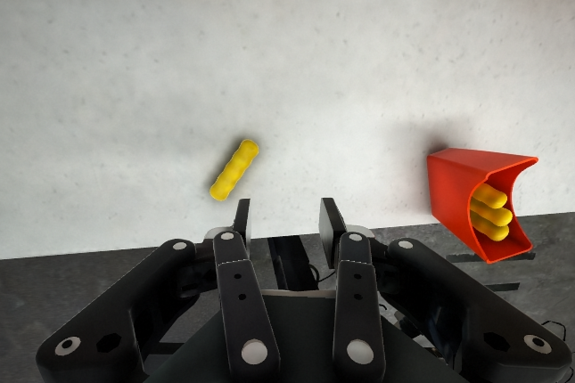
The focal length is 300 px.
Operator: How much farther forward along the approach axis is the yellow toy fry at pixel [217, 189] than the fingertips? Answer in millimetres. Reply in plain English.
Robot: Depth-wise, along the approach, the yellow toy fry at pixel [217, 189] lies in front of the fingers by 60 mm.
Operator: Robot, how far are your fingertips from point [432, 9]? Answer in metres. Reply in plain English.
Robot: The straight-line distance between the gripper tips and point [432, 9] is 0.181 m.
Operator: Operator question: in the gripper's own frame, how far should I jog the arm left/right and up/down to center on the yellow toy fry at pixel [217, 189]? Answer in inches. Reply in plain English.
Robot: Aligning the claw with the yellow toy fry at pixel [217, 189] in the gripper frame takes 1.9 in left and 0.5 in down.
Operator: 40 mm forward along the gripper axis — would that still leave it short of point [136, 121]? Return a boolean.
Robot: True
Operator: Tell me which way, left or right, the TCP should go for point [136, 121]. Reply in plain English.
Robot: Relative to the end effector, point [136, 121] falls on the left.
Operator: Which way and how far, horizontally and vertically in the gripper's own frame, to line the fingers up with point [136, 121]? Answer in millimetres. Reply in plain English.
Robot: The in-plane displacement from the gripper axis to point [136, 121] amounts to 105 mm left and 39 mm up.
